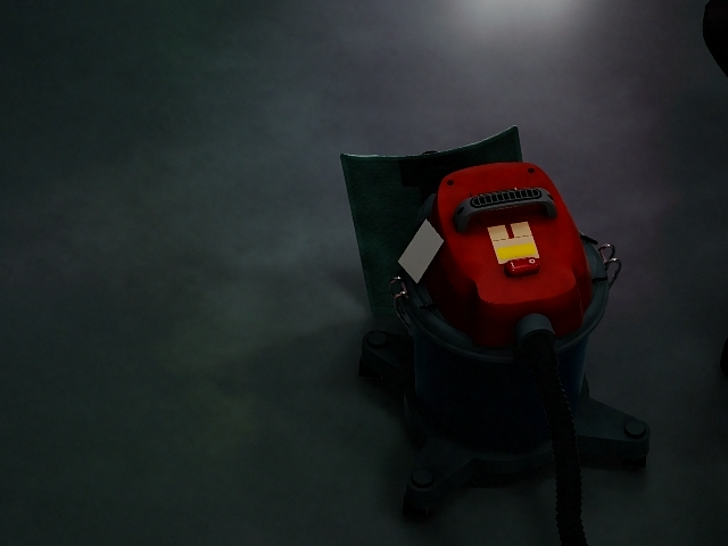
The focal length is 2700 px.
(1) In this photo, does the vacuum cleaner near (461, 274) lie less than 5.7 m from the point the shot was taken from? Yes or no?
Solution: Yes
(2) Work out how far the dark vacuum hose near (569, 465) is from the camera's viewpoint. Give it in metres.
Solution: 3.63
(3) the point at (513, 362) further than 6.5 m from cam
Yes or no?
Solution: No
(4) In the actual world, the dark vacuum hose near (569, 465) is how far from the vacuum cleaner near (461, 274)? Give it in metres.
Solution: 0.31
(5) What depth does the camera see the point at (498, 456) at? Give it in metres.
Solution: 3.91
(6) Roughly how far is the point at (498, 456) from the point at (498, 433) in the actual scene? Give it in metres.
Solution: 0.04
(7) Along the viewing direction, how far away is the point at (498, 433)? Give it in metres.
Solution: 3.89
